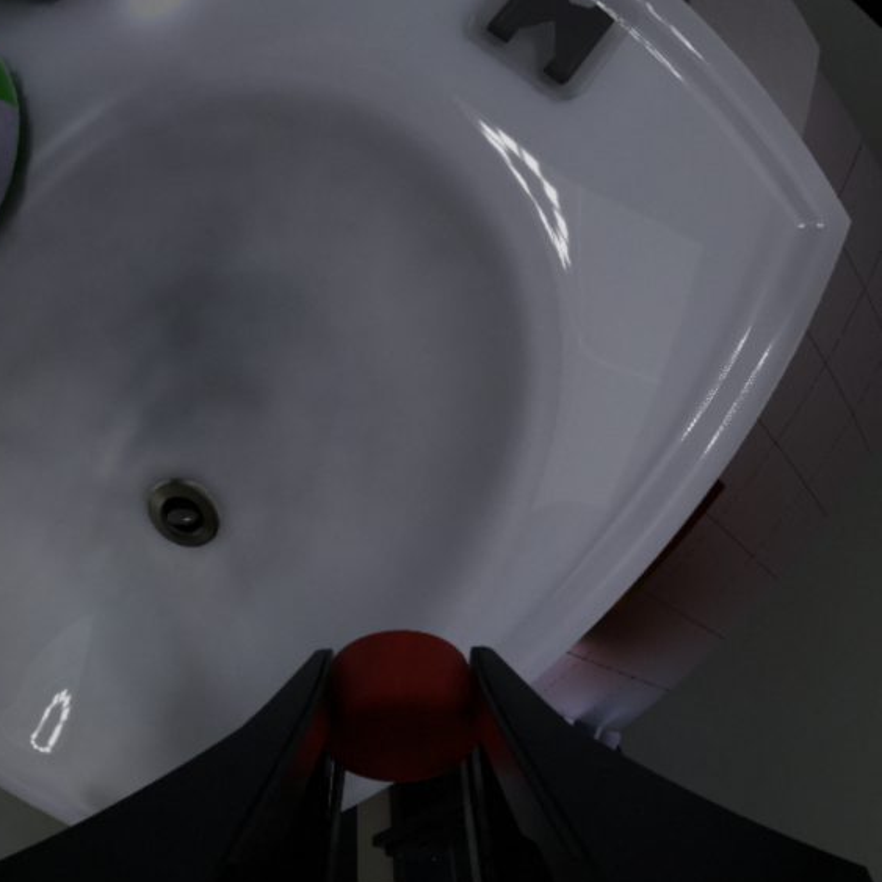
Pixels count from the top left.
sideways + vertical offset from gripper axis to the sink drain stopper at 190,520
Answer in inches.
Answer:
Go 6.2 inches to the left and 4.0 inches down.
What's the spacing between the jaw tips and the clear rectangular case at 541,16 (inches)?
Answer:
Distance is 7.8 inches.
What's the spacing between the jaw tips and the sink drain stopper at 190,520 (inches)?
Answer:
Distance is 12.4 inches.
